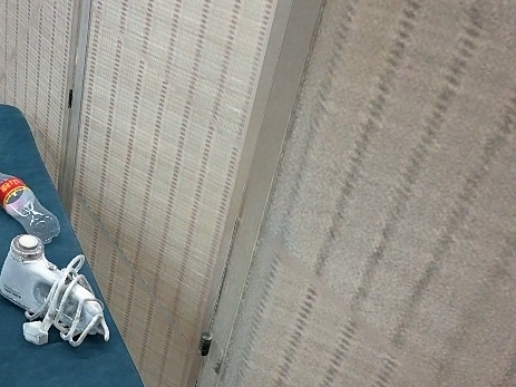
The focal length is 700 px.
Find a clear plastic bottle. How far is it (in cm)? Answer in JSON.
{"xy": [42, 222], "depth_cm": 130.8}
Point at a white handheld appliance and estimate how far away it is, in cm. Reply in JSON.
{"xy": [48, 287], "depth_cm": 118.2}
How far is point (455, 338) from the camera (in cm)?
84.9
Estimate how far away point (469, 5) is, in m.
0.687
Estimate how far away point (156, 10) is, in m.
1.409
